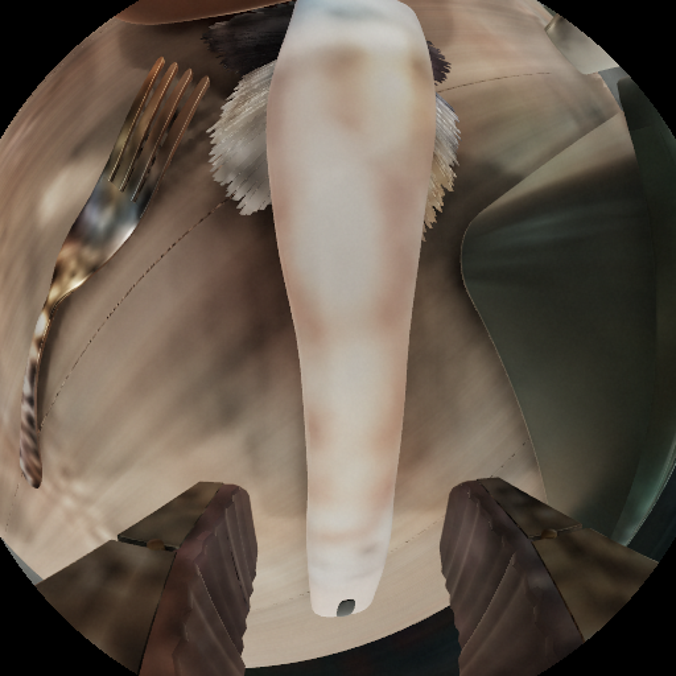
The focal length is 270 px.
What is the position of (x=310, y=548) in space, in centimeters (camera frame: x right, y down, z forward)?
(-0.8, 6.0, 6.0)

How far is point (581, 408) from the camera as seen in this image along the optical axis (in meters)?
0.048

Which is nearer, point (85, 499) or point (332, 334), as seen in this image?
point (332, 334)

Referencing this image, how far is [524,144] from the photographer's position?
0.254ft

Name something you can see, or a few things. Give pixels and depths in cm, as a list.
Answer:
- metal utensil (102, 218): 5.5 cm
- white handled brush (339, 169): 3.5 cm

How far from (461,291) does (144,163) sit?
0.105 meters

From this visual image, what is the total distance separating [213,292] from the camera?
0.069 meters

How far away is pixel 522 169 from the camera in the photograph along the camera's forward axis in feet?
0.259

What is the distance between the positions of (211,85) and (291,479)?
13.8 cm

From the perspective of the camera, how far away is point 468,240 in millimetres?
68

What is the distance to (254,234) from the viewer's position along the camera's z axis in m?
0.068

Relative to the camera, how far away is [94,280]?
0.196 feet

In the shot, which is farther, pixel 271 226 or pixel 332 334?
pixel 271 226

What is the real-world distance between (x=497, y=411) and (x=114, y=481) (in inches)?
6.27

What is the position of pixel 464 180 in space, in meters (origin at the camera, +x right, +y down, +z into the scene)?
(0.044, -0.055, 0.076)

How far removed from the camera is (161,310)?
0.218 feet

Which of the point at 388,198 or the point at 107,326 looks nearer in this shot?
the point at 388,198

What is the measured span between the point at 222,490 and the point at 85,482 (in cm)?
9.0
